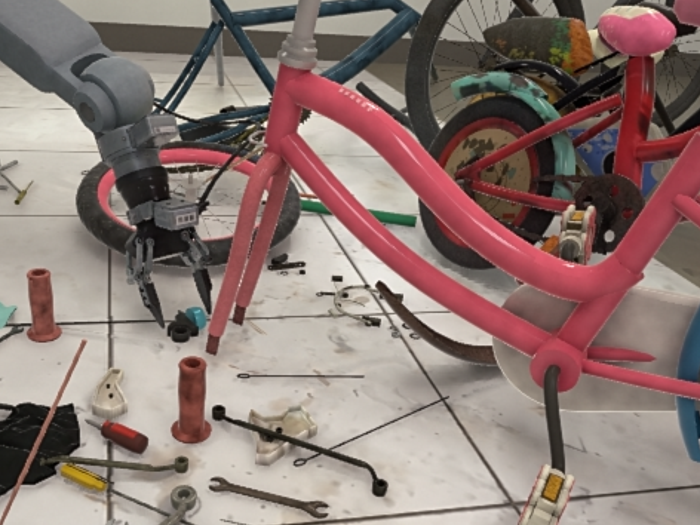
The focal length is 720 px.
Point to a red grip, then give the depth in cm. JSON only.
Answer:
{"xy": [195, 396], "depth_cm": 70.3}

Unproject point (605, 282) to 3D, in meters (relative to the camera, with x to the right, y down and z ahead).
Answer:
(0.231, 0.020, 0.683)

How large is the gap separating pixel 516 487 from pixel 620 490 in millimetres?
109

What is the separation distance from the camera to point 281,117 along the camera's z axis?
773mm

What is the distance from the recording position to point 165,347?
0.881 m

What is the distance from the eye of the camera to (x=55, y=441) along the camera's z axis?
677 mm

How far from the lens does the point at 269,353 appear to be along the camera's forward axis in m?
0.900

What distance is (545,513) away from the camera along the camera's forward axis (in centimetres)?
60.9

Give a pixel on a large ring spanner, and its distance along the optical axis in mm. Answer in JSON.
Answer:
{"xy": [184, 499], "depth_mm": 631}

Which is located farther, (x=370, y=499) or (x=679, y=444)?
(x=679, y=444)

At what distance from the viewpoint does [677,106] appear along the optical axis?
2.320 m

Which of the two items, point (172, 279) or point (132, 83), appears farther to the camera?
point (172, 279)

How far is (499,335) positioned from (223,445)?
1.000 ft

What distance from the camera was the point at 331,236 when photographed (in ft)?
4.198

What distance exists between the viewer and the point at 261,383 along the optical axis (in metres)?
0.837

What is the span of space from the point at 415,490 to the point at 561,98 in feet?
2.543

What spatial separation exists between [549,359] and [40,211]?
3.029 feet

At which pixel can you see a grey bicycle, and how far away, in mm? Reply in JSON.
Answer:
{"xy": [550, 37], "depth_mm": 1335}

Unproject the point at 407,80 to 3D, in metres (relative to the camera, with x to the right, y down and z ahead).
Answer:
(0.111, -0.366, 1.512)
